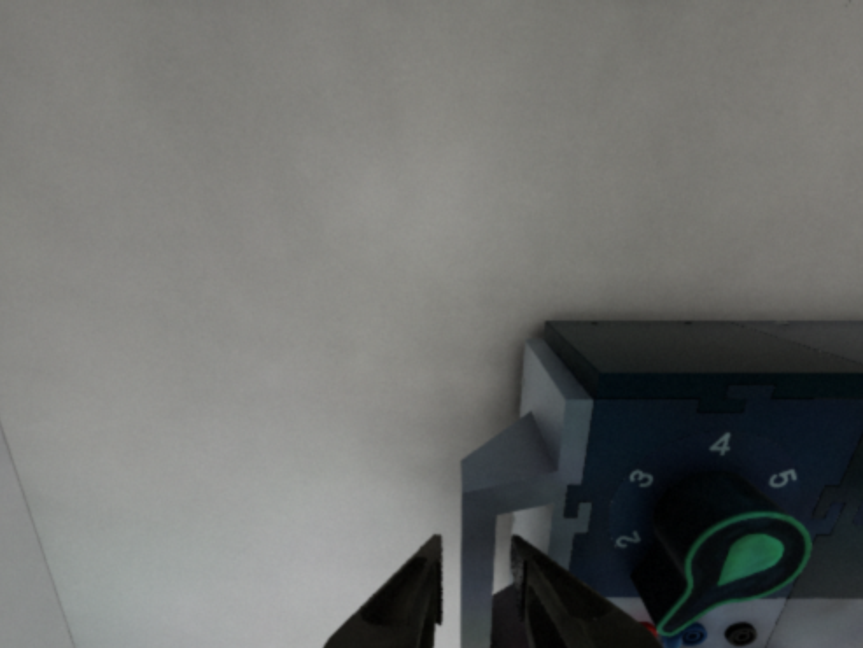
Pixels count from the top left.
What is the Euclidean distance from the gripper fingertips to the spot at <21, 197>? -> 28.6 cm
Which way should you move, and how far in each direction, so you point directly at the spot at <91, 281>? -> left: 21.2 cm and up: 11.1 cm
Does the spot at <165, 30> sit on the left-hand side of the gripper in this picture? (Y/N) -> Y
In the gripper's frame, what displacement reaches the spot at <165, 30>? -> left: 13.9 cm, up: 22.0 cm and forward: 5.0 cm
